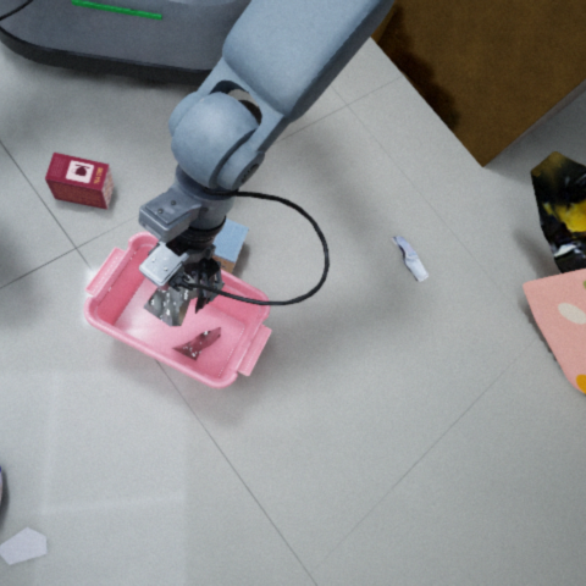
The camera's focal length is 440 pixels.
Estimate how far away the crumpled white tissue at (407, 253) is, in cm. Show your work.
Physical span: about 11.8 cm
Edge pixels: (398, 237), (422, 279)
Apparent span = sqrt((422 - 398)^2 + (279 - 237)^2) = 48 px
Distance from the camera = focal length * physical span / apparent span = 440 * 11.8 / 48 = 108.2 cm
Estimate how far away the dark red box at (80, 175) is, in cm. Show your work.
Physical span: about 9.3 cm
Edge pixels: (75, 202), (84, 158)
Apparent span = sqrt((84 - 75)^2 + (202 - 158)^2) = 45 px
Distance from the camera = focal length * physical span / apparent span = 440 * 9.3 / 45 = 90.9 cm
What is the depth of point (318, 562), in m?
0.817
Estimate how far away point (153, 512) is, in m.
0.777
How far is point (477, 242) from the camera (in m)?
1.139
